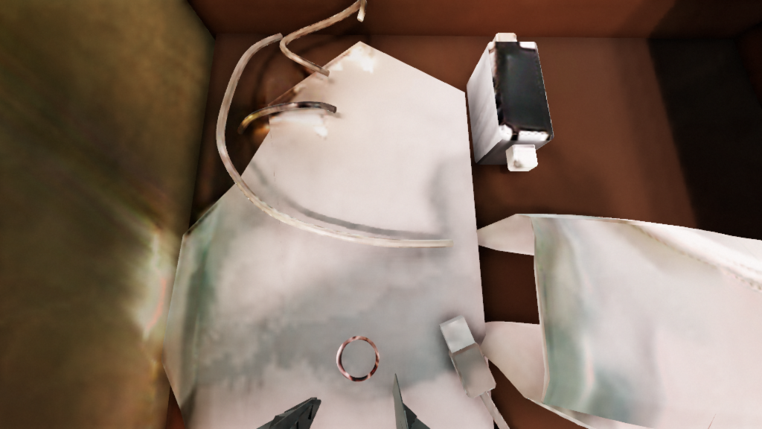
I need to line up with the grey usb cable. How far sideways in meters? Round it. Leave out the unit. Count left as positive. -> -0.05
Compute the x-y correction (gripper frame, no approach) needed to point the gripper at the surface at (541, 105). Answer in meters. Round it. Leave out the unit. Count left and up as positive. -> -0.09, 0.12
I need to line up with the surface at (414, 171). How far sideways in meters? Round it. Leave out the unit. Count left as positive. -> -0.03
